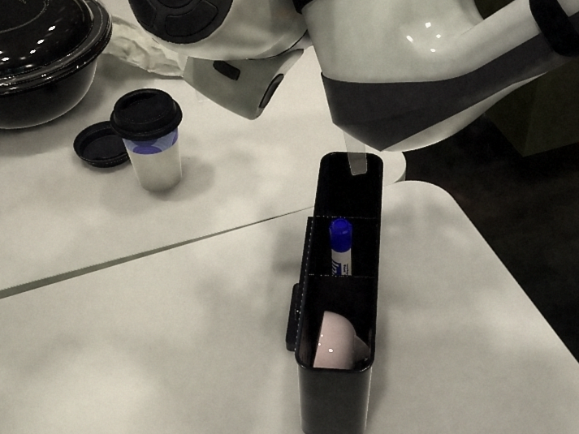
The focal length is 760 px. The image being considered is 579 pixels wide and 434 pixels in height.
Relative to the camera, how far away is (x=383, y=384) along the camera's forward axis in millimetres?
703

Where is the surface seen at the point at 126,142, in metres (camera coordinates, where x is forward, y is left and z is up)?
(0.864, 0.183, 0.084)

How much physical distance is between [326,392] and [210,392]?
0.145 metres

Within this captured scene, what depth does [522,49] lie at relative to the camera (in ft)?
1.154

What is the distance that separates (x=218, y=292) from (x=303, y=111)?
0.323m

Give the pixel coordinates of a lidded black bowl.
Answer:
[14, 39]

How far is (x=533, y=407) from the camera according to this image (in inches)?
26.59

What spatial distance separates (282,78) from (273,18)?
0.415ft

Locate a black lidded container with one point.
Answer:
[24,107]

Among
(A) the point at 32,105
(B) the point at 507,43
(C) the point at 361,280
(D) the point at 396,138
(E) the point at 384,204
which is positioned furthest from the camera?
(A) the point at 32,105

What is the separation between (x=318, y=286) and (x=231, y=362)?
13.2 centimetres

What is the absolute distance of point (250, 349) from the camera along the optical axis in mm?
741

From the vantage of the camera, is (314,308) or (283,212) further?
(283,212)

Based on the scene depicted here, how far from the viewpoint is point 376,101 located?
0.407m

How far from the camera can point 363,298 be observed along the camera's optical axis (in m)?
0.668

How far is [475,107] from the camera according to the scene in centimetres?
40.3

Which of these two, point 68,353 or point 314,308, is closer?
point 314,308

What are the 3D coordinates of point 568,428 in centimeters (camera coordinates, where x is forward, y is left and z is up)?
(65.8, -24.5, -18.6)

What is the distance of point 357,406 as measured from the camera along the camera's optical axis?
0.623 m
